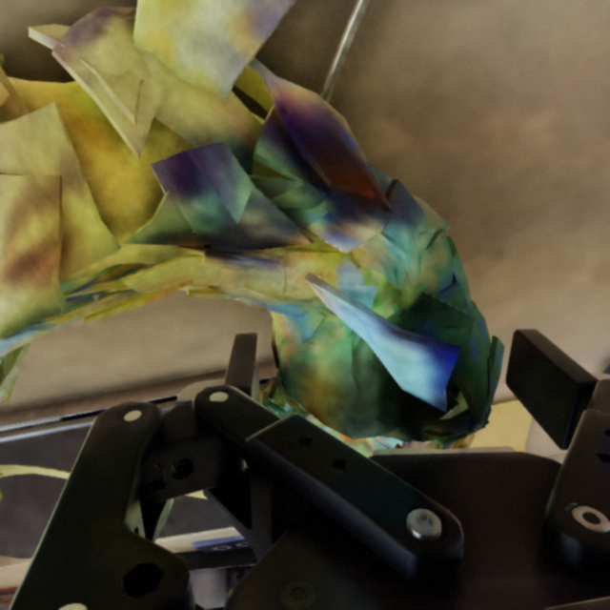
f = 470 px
Looking through the camera, pixel column 521, row 44 is about 0.11 m away.
The depth of pixel column 523, row 303 exceeds that of pixel column 107, row 56 by 0.12 m.
Looking through the camera, pixel column 110, row 357 is about 0.20 m away.
The actual distance between pixel column 441, row 177 and pixel column 110, row 357 is close to 0.15 m.
The camera depth at pixel column 152, row 482 is 0.11 m.
The z-distance from the camera to pixel column 441, row 177 is 0.14 m.
In this image, the depth of pixel column 270, row 346 is roughly 0.21 m.
